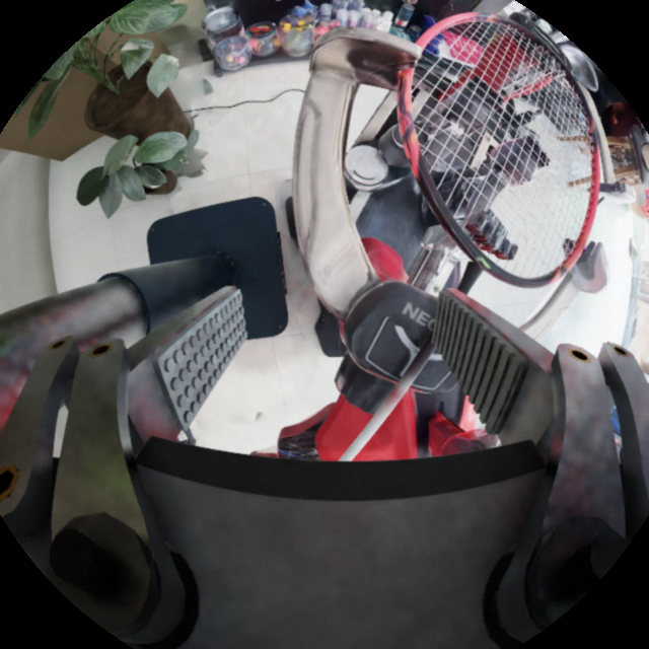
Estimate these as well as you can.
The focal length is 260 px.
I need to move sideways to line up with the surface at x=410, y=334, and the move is 0.042m to the right.
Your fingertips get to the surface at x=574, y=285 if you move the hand 0.216m to the right, 0.007m up and 0.067m forward.
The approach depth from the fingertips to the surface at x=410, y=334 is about 0.033m.
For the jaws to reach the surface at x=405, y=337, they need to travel 0.039m to the right, 0.029m down and 0.033m forward.
